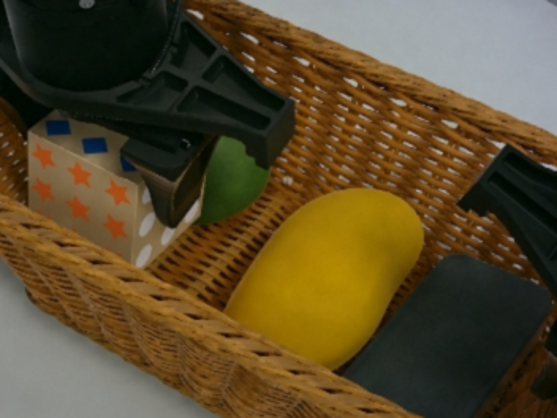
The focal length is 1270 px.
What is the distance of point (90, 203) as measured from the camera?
1.691ft

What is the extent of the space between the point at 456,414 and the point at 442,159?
13.0cm

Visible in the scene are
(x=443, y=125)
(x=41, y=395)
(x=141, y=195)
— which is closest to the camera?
(x=141, y=195)

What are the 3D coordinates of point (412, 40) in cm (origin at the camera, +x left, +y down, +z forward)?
(-8.2, -10.4, 78.3)

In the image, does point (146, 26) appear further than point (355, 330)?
No

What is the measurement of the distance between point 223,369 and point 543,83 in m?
0.352

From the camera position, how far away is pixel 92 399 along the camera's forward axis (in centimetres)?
54.7

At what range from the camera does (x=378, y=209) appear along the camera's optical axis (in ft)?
1.834

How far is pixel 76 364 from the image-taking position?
0.560m

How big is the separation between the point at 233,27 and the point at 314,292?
16.3 cm

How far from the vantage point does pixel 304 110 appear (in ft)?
2.006

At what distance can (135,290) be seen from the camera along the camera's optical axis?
1.546ft

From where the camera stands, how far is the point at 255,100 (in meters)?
0.455

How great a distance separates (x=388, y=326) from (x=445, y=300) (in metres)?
0.031

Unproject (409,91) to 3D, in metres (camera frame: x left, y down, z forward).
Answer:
(-0.060, -0.054, 0.584)

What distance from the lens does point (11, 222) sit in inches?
19.18

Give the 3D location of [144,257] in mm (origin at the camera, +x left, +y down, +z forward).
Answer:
(56, 20, 533)

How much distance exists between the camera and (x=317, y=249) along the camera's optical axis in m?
0.532

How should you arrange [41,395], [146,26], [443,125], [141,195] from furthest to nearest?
[443,125]
[41,395]
[141,195]
[146,26]

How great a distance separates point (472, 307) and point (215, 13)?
7.53 inches

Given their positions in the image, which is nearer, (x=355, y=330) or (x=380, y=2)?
(x=355, y=330)

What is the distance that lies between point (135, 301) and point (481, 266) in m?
0.179

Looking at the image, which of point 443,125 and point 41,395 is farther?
point 443,125
